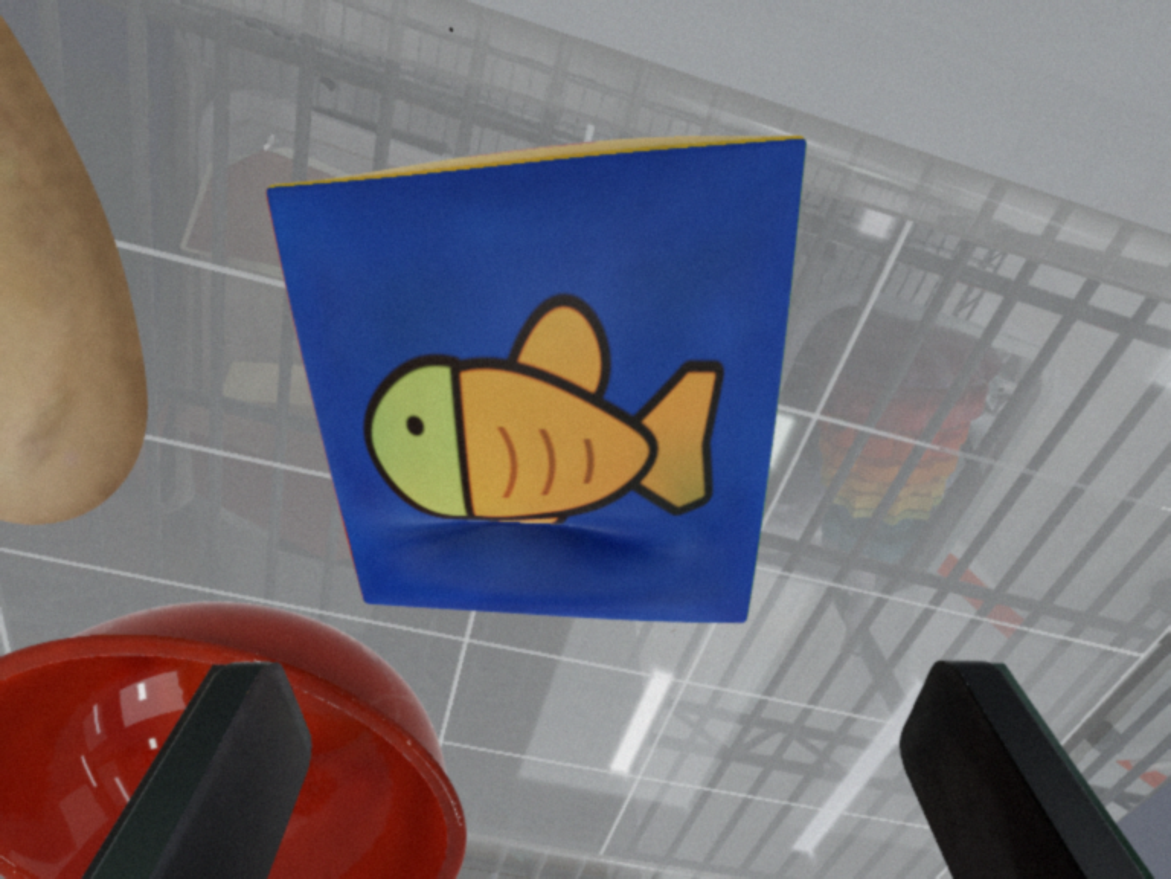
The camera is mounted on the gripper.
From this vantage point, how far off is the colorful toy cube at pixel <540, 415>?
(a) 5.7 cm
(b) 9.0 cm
b
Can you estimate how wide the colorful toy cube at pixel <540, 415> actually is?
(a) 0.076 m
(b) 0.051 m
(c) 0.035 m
a
